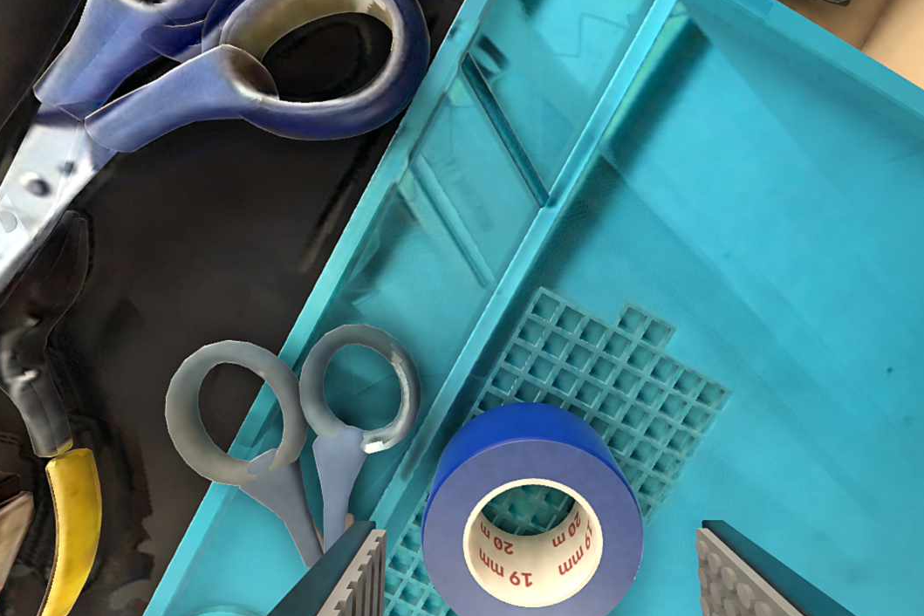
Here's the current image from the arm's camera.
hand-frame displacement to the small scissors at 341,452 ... 50 mm left; 21 mm up; 9 mm forward
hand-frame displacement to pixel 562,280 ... 9 mm right; 67 mm up; 9 mm forward
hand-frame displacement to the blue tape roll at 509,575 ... 6 mm left; 10 mm down; 13 mm forward
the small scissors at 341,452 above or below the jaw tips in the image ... above
